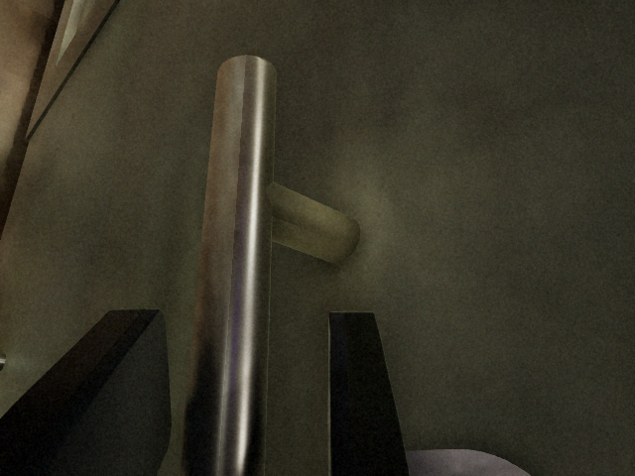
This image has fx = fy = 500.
From this vantage point, how far off is the cabinet door seen at (79,36)? [millimetres] Answer in a sentence. The range from the camera to the cabinet door seen at (79,36) is 432 mm.
For this image, determine the depth of the point at (536,372). [millimetres] Answer in a sentence. From where the picture was taken, the point at (536,372) is about 67 mm away.
Can you tell how far the point at (95,281) is from the camera? [millimetres] Answer in a sentence. The estimated depth of the point at (95,281) from the camera is 212 mm.
What's the distance from my viewpoint to the point at (350,114)? [millimetres] Answer in a sentence. The distance between the lens and the point at (350,114) is 113 mm.
